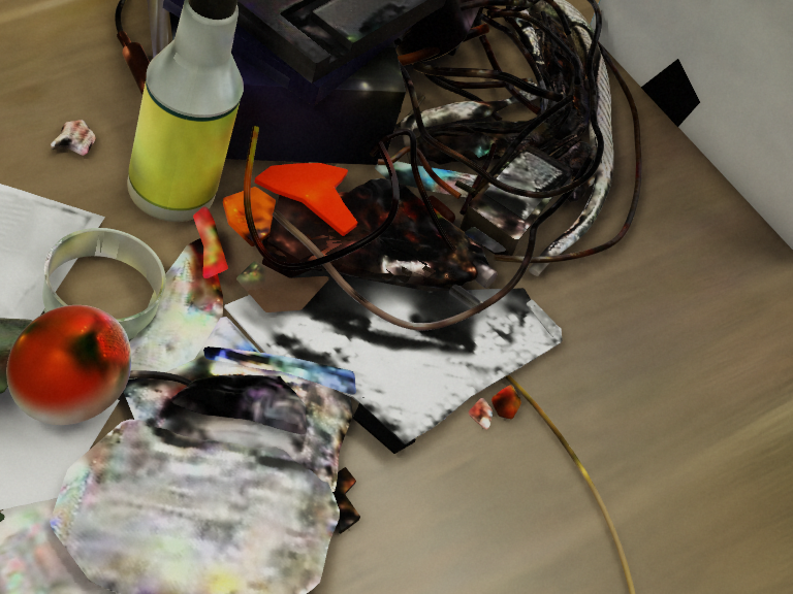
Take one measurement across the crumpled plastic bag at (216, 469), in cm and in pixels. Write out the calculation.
True size ≈ 16.1 cm
Endpoints: (108, 433), (339, 510)
Apparent size = sqrt((339 - 108)^2 + (510 - 433)^2) = 243 px
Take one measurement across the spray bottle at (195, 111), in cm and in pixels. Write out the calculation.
True size ≈ 6.7 cm
Endpoints: (141, 102), (235, 119)
Apparent size = sqrt((235 - 141)^2 + (119 - 102)^2) = 96 px
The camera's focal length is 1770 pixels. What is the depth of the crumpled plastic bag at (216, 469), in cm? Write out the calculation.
Depth = focal length * true size / apparent size = 1770 * 16.1 / 243 = 117.3 cm
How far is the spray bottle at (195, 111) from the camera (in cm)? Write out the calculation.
Depth = focal length * true size / apparent size = 1770 * 6.7 / 96 = 123.5 cm
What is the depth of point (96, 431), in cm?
117.9
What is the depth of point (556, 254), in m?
1.346
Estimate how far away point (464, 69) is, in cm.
143.2
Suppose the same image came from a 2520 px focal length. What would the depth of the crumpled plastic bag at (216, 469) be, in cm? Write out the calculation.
Depth = focal length * true size / apparent size = 2520 * 16.1 / 243 = 167.0 cm
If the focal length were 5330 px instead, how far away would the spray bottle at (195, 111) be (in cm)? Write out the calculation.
Depth = focal length * true size / apparent size = 5330 * 6.7 / 96 = 372.0 cm
